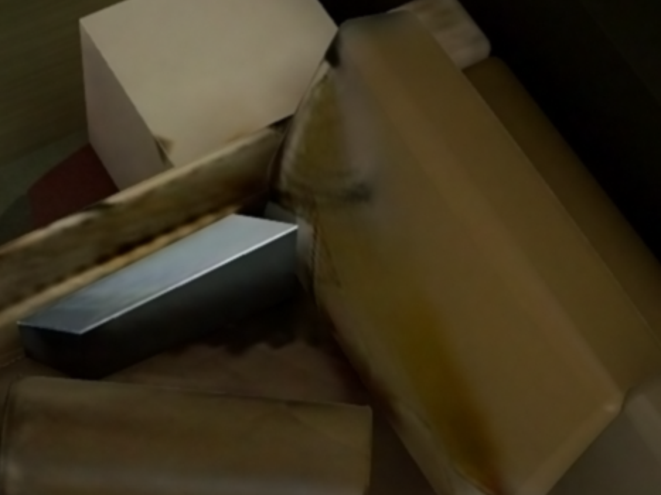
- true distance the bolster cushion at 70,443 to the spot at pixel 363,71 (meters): 0.6
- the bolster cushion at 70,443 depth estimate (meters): 2.0
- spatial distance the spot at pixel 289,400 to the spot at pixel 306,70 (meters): 0.7
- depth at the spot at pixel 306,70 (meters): 2.6
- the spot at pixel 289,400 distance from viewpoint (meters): 2.1
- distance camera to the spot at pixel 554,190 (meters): 2.2
